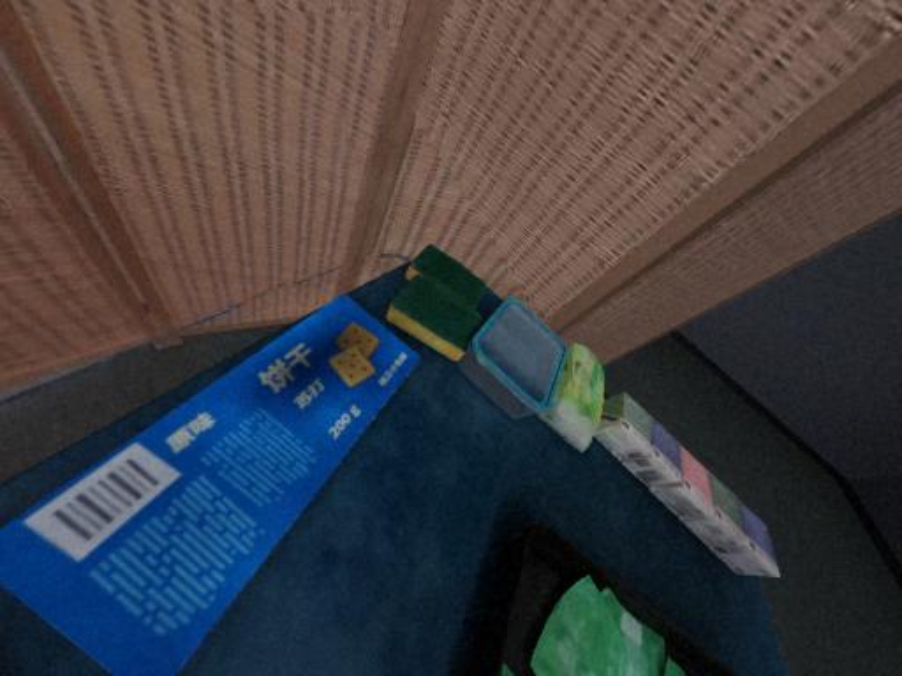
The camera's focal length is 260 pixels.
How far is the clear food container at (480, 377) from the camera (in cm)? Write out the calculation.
Actual size ≈ 10.1 cm
Edge pixels: (463, 355), (523, 417)
Size in pixels = sqrt((523 - 463)^2 + (417 - 355)^2) = 86 px
Distance = focal length * actual size / size in pixels = 260 * 10.1 / 86 = 30.5 cm
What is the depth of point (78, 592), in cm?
10.9
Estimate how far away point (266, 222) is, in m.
0.638
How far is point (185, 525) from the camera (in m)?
0.132
